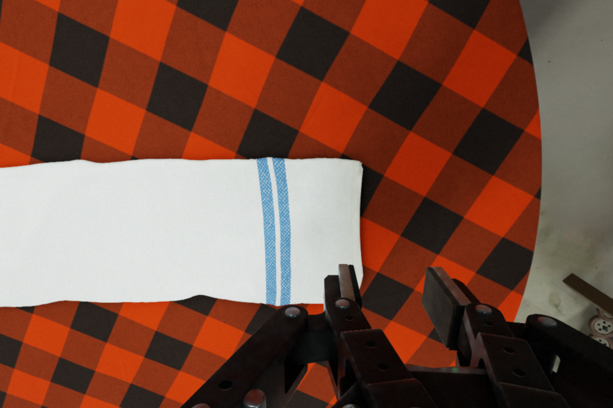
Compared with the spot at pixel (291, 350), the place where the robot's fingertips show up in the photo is higher.
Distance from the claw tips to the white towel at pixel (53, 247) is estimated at 31.2 centimetres.
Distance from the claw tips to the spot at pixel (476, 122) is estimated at 17.6 centimetres.
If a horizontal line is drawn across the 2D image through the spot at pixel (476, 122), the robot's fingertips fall below it.
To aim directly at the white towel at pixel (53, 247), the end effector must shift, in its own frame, down.
